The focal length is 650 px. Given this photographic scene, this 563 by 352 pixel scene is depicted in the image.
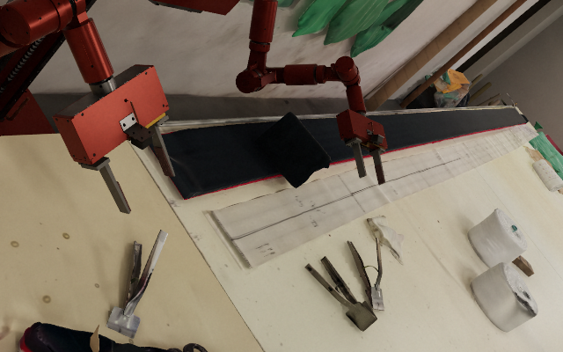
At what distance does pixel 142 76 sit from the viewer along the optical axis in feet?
3.105

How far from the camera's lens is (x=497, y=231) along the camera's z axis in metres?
2.483

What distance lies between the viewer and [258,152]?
5.546 feet

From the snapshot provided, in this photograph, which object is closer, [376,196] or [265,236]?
[265,236]

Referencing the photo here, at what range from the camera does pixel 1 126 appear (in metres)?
1.869

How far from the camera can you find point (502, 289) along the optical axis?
215.5 cm

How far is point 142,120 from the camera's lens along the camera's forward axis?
0.956 m

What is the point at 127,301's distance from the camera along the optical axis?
3.501 feet

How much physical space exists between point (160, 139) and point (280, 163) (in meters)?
0.668

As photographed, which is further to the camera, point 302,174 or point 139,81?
point 302,174

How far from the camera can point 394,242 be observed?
197.5 centimetres

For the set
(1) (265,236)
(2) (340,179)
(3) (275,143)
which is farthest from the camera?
(2) (340,179)

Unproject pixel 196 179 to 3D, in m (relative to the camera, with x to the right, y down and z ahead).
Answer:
(-0.183, 0.009, 1.399)

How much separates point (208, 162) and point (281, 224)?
248mm

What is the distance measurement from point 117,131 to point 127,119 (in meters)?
0.024

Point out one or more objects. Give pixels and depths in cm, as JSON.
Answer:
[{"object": "white roll", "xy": [498, 239], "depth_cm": 248.0}, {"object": "dark fabric roll", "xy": [288, 138], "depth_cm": 162.5}, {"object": "silver clamp", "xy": [118, 322], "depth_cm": 102.3}, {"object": "white pattern strip", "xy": [267, 232], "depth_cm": 152.9}]

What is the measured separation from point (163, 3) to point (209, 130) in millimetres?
340

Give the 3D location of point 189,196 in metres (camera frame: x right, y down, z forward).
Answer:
(-0.193, 0.043, 1.358)
